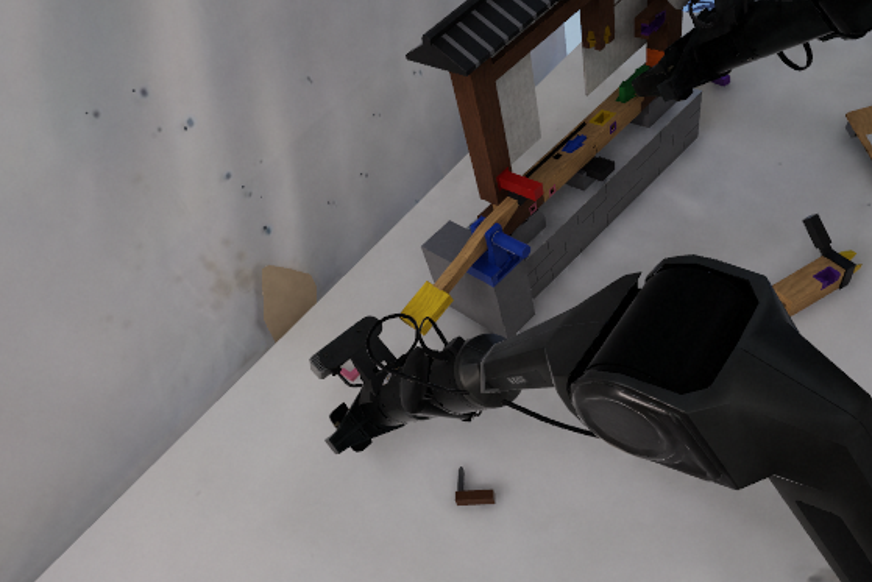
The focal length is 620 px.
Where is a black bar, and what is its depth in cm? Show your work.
Position in the image: (841, 261)
Endpoints: (812, 215), (850, 281)
Span in the image = sqrt((850 - 812)^2 + (281 - 215)^2) = 76 px
Real span: about 8.4 cm
Distance from the camera = focal length * real span / span in the image = 620 * 8.4 / 76 = 68.5 cm
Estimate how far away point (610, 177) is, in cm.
81.0
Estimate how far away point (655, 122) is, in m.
0.84
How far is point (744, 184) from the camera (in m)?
0.83
